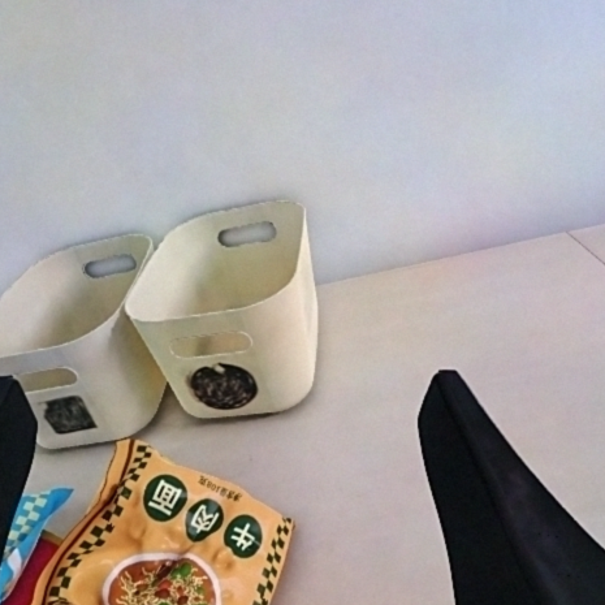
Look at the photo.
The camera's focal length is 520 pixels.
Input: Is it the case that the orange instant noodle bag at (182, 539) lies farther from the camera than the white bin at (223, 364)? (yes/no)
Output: no
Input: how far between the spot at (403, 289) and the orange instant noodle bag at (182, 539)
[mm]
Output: approx. 433 millimetres
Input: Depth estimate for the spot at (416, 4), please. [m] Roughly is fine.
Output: approx. 0.57 metres
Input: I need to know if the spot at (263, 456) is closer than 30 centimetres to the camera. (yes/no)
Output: no
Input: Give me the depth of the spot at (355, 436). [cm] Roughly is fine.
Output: approx. 50 centimetres
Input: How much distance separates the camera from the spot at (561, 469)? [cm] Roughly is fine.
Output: approx. 43 centimetres
